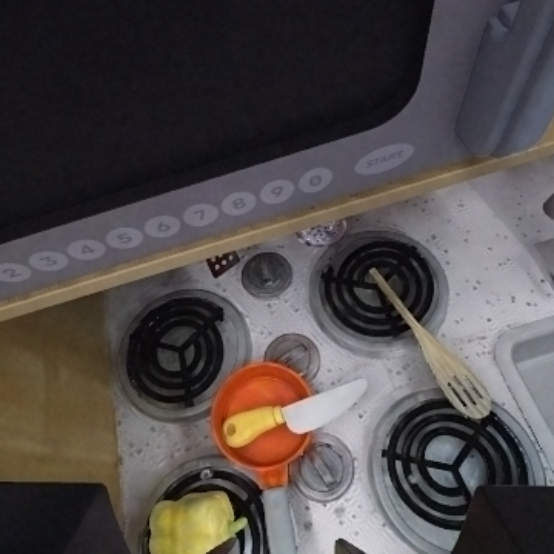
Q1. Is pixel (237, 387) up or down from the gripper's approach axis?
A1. Down.

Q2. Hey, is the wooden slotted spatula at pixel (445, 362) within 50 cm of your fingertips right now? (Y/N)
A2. Y.

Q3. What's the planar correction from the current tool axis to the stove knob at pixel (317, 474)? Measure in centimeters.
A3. Right 2.8 cm, down 13.5 cm.

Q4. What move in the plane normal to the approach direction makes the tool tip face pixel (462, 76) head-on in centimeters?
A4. Right 5.8 cm, up 14.8 cm.

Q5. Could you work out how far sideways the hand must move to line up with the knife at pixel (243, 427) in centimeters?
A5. Left 3.3 cm.

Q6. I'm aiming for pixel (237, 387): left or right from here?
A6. Left.

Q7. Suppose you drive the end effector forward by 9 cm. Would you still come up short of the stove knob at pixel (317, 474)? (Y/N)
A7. Y.

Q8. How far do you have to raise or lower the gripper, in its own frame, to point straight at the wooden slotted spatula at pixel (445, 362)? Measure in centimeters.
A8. Down 5.5 cm.

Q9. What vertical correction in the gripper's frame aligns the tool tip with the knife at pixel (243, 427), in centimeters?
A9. Down 10.1 cm.

